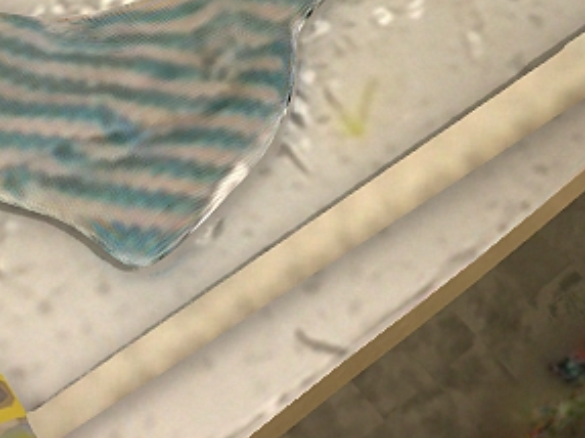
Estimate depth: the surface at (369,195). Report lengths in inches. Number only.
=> 17
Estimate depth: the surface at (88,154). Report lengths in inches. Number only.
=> 18
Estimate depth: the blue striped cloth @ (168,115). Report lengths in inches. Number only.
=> 18
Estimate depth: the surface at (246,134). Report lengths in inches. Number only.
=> 18
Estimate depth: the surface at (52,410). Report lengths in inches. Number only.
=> 16
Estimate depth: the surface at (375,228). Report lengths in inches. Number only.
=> 17
